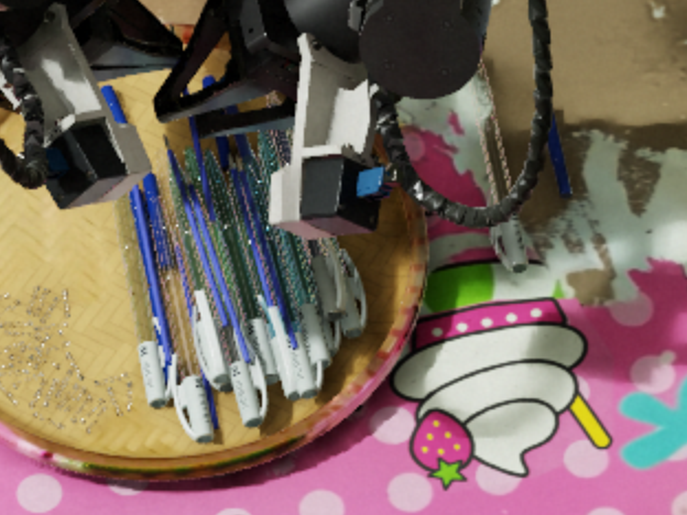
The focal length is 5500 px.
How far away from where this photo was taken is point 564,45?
2832mm

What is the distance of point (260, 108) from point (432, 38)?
6.85 inches

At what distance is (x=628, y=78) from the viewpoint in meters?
2.82

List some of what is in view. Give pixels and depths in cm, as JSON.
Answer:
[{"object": "pen casing", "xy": [300, 357], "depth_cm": 270.0}]

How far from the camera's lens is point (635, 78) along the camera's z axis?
281.9 centimetres

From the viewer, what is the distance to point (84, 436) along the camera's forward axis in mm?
2696

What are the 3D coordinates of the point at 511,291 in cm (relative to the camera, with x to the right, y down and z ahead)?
(8.4, 1.7, 274.6)

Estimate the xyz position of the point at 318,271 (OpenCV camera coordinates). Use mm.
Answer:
(-13, 7, 2730)

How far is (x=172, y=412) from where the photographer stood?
106.44 inches

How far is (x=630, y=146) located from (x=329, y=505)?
262 millimetres

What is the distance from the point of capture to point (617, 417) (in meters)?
2.70

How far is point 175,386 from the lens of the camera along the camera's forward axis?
8.865 ft

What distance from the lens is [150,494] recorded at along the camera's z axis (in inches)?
105.55

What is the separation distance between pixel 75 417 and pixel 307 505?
0.12 metres
